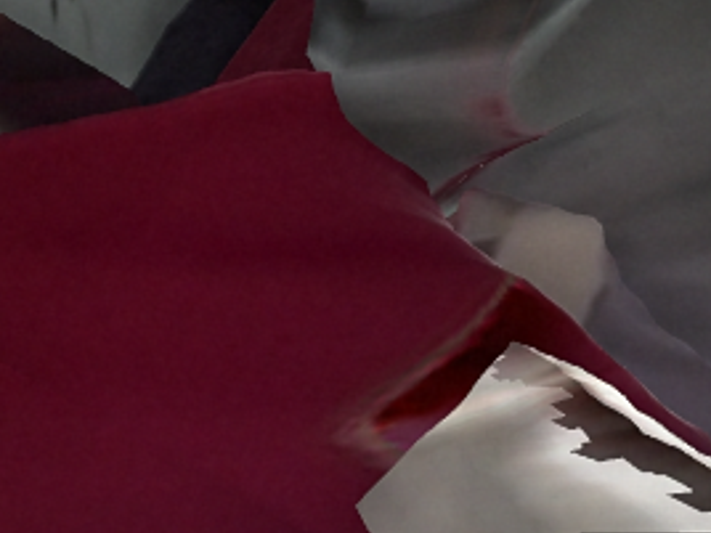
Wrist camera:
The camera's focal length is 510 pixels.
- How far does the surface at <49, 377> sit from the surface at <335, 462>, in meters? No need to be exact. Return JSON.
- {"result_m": 0.05}
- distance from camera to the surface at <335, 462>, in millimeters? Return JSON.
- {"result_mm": 72}
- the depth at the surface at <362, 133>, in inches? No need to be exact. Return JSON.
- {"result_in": 5}
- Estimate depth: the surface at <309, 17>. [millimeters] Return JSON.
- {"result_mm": 169}
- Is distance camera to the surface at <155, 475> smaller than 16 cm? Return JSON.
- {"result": true}
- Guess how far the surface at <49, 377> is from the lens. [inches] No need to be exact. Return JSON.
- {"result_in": 3}
